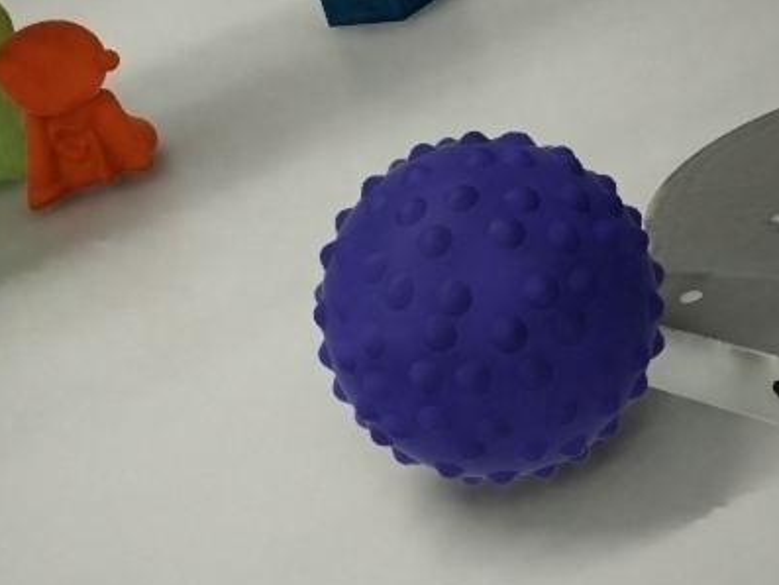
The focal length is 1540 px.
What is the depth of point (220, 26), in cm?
91.7
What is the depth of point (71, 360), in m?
0.549
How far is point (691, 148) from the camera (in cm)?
54.3
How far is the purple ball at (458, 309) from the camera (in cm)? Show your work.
Real span ≈ 8.3 cm
Edges: (313, 309), (665, 309)
Span in the image = 665 − 313 = 352 px
Distance = focal length × real span ÷ span in the image = 1540 × 8.3 ÷ 352 = 36.3 cm
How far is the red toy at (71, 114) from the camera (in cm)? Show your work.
Real span ≈ 7.7 cm
Edges: (37, 21), (97, 184)
Span in the image = √((97 − 37)² + (184 − 21)²) = 174 px
Distance = focal length × real span ÷ span in the image = 1540 × 7.7 ÷ 174 = 68.1 cm
